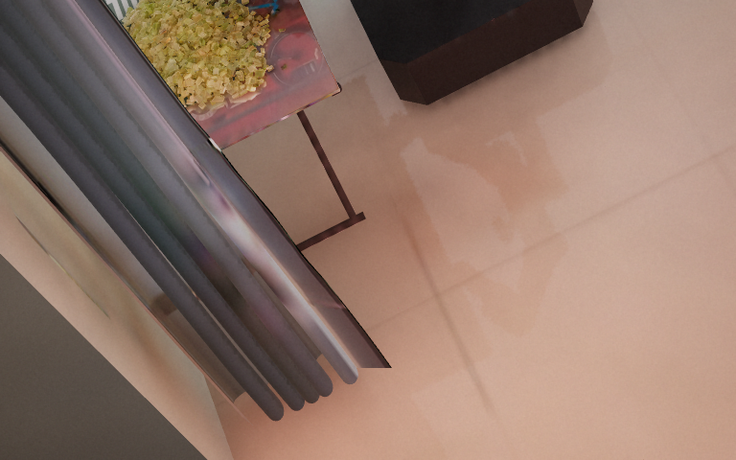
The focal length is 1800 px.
1. In this picture, how far from the camera is the grey curtain at (58,126)?
The depth is 3.61 meters.
2. Distance between point (367,268) and the grey curtain at (58,126) please
Around 1.45 meters.
3. Is point (109,374) more than 8 meters from where the picture was taken?
no
4. Camera distance of point (344,71)?
About 5.24 meters.
5. So is point (644,126) further from the camera than 3 meters, would you say?
yes
6. Camera-wise, point (65,443) or point (367,268), which is closer?
It looks like point (65,443) is nearer.
7. Find the depth of point (367,33).
Roughly 4.96 meters.
8. How far into the scene is point (605,261), counting from the camera?
The camera is 4.67 meters from point (605,261).
